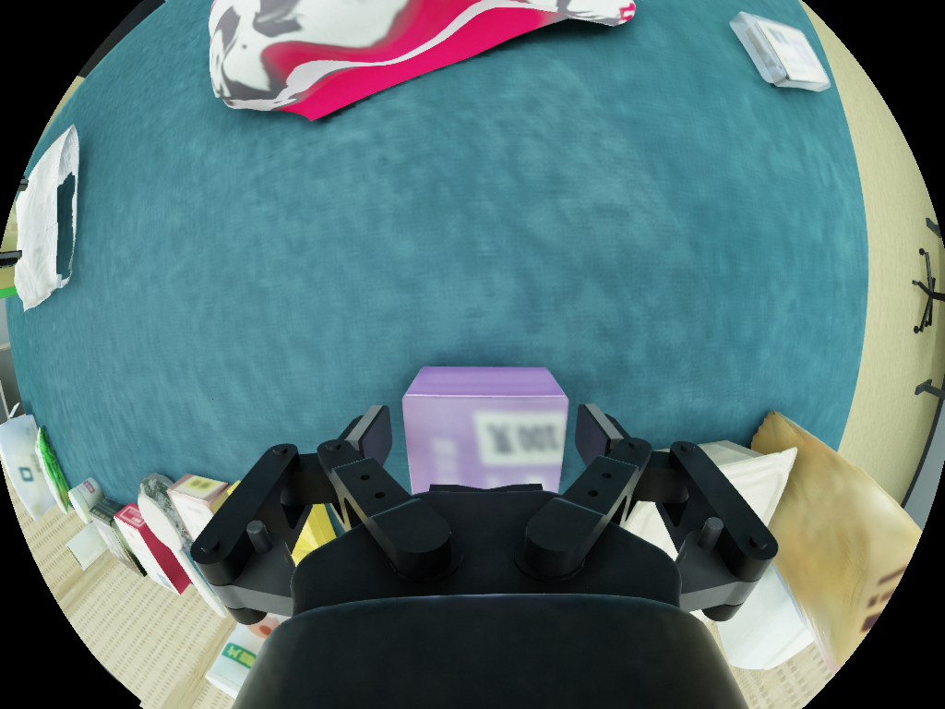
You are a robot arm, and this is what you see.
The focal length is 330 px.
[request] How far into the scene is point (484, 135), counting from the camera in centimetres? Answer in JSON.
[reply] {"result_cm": 14.4}
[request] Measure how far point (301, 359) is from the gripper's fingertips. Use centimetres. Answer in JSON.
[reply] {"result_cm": 10.9}
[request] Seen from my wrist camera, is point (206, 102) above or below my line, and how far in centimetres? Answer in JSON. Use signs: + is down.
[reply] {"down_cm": -20.9}
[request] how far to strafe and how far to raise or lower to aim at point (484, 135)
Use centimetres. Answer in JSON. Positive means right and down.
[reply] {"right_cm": 0.0, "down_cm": -14.0}
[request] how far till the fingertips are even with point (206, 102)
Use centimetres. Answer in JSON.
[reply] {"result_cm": 2.6}
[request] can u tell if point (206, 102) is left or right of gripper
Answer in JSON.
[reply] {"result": "left"}
